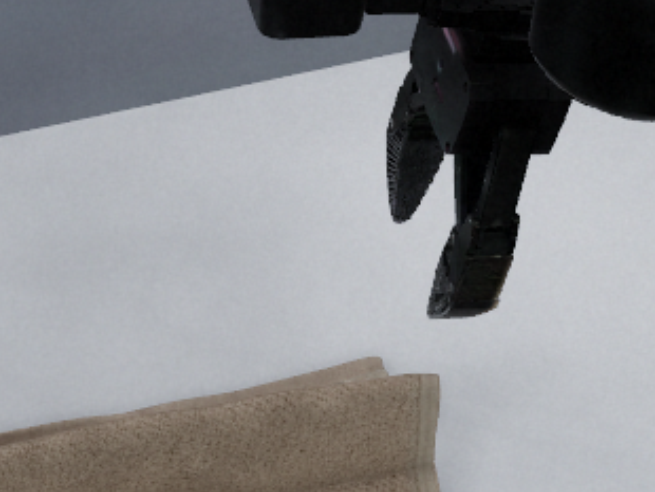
more distant of the point at (448, 102) / the point at (256, 286): point at (256, 286)
the point at (174, 53) to the point at (303, 294) dist (cm): 129.6
the point at (263, 372) distance from the point at (448, 102) (cm): 37.9
the point at (176, 372) ↔ the point at (256, 286) distance (cm): 8.9
camera-to-point at (303, 294) distance (cm): 110.0
camera range to the point at (176, 372) (cm): 106.3
deeper of the point at (372, 100) and the point at (174, 53): point at (174, 53)
the point at (263, 372) distance from viewpoint (cm): 106.2
